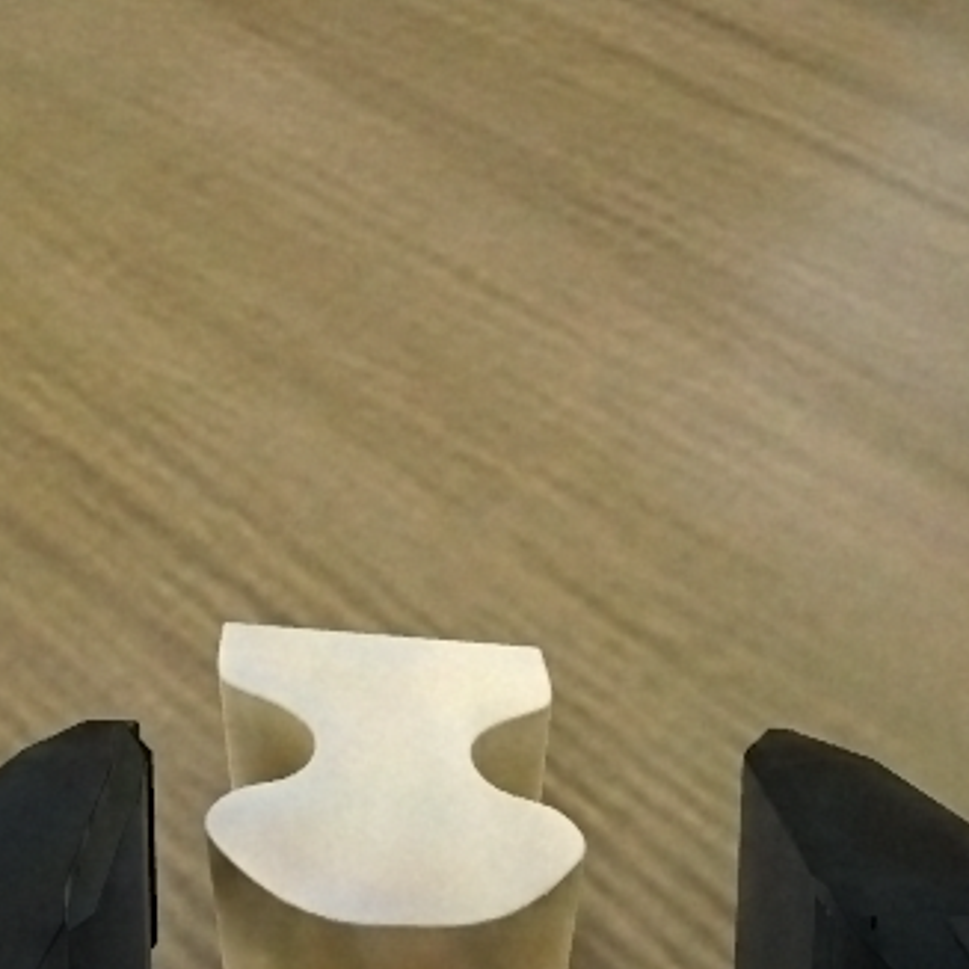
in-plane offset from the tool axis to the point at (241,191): 3.0 centimetres left / 5.4 centimetres up
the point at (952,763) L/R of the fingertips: right
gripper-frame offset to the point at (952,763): 6.4 centimetres right / 1.3 centimetres down / 5.3 centimetres forward
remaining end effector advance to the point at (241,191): 13.5 centimetres
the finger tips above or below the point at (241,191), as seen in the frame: below
